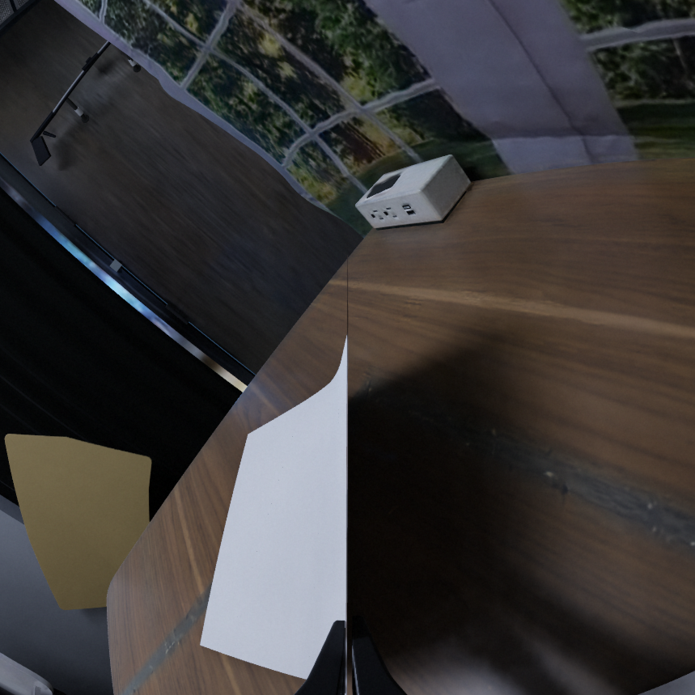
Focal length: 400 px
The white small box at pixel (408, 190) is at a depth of 40.6 cm.
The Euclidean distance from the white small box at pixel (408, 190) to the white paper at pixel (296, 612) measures 39.7 cm.
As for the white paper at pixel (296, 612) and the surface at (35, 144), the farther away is the surface at (35, 144).
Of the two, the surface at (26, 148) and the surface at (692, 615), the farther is the surface at (26, 148).
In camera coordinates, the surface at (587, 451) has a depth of 16.8 cm.
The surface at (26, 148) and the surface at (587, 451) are 185.9 cm apart.
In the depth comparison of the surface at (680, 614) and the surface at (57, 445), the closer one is the surface at (680, 614).
